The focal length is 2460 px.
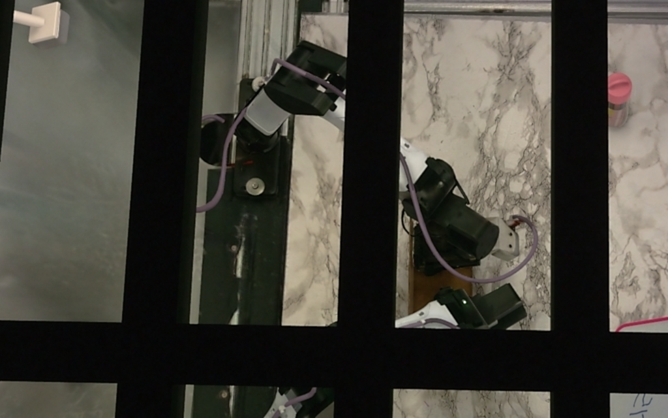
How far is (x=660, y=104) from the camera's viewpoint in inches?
155.69

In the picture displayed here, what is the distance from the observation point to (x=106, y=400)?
3.810m

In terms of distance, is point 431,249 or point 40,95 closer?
point 431,249

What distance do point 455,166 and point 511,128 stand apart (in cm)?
11.1

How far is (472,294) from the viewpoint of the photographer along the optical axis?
384.9 cm

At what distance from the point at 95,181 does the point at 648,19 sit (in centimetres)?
93.5

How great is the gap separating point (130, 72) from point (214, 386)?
0.558m

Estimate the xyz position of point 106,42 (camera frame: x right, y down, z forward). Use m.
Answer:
(-0.373, -0.272, 4.038)

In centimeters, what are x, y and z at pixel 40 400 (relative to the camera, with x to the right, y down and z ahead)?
(-45.5, 29.6, 381.5)

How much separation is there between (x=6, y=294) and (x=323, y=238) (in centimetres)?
50.8

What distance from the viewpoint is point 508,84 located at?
3.980 m

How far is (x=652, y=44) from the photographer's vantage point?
3.995m

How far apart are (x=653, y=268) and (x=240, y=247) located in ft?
2.132

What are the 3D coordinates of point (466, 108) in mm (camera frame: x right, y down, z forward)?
(213, -162, 3968)

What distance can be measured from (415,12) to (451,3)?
63mm

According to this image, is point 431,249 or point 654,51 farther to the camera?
point 654,51

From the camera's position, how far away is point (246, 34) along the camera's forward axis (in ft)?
13.276

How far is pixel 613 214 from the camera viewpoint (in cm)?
388.8

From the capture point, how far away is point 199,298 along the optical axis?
3866mm

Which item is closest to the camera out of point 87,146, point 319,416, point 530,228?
point 319,416

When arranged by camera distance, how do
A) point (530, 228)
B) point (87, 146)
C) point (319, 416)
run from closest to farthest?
1. point (319, 416)
2. point (530, 228)
3. point (87, 146)

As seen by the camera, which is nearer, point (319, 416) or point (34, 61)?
point (319, 416)

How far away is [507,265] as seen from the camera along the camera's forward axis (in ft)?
12.678
